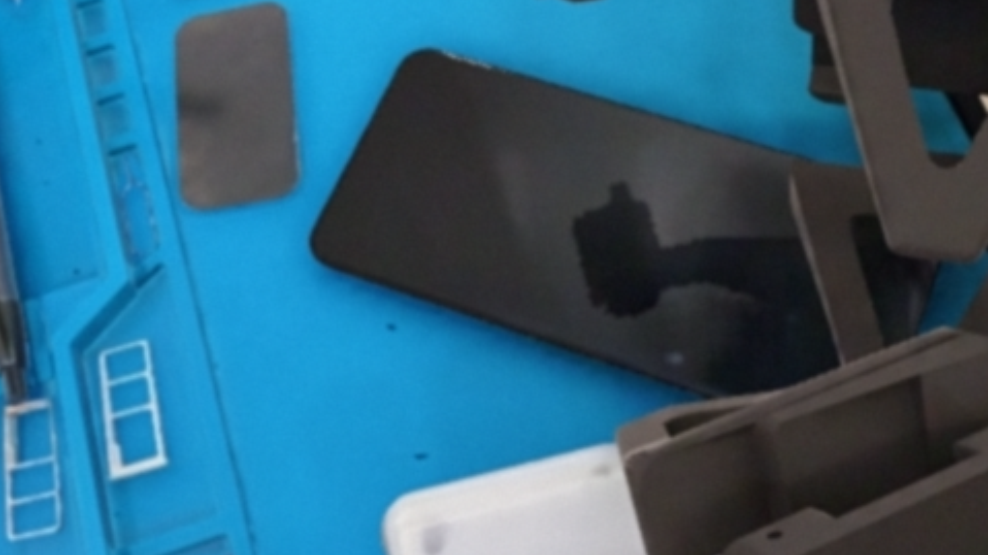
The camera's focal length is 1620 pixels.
Question: Measure the width of the prying card located at (240, 151) from the image. Give it in m. Format: JSON
Answer: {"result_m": 0.036}

